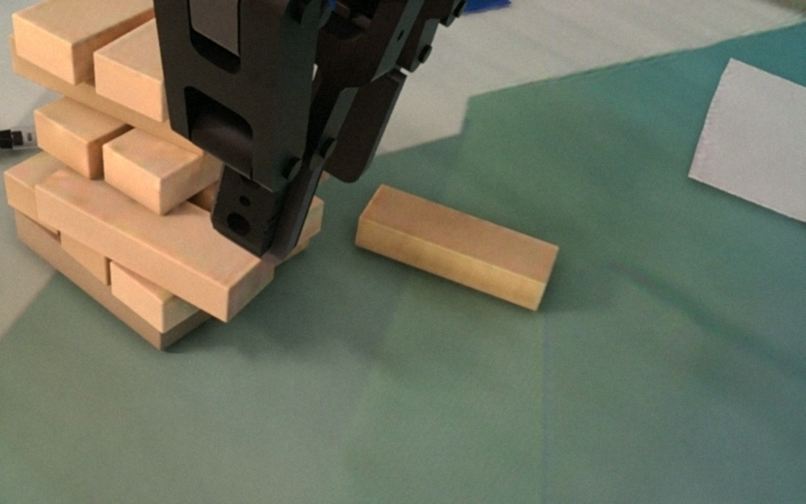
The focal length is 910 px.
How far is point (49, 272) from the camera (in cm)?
32.0
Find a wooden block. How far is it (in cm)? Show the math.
Position in the image: (437, 229)
Edges: (362, 211), (548, 279)
Apparent size = √((548 - 362)² + (279 - 211)²) = 198 px
True size ≈ 7.5 cm
Distance = focal length × true size / apparent size = 910 × 7.5 / 198 = 34.5 cm
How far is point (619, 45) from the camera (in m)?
0.525
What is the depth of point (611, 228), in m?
0.394
